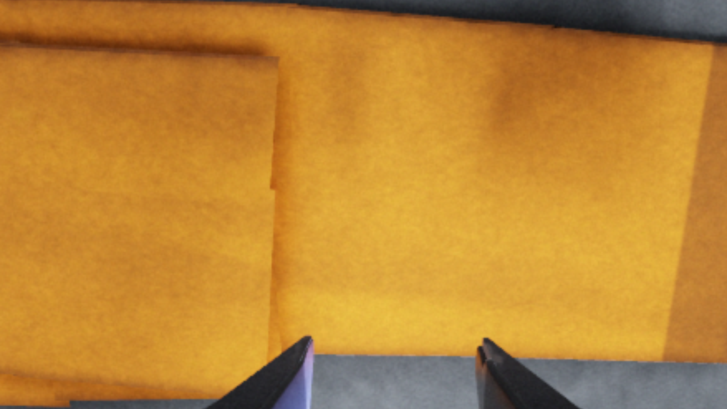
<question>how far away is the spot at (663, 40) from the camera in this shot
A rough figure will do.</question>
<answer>7 in.</answer>
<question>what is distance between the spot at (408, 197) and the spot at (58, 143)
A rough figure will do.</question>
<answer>4 in.</answer>
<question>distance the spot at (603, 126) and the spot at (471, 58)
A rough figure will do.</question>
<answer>2 in.</answer>
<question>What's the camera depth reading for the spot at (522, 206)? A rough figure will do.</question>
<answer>7 in.</answer>
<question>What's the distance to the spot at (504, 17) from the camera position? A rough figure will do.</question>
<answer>7 in.</answer>
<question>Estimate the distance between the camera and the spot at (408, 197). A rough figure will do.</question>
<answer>8 in.</answer>
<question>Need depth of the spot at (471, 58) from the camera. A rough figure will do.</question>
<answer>7 in.</answer>
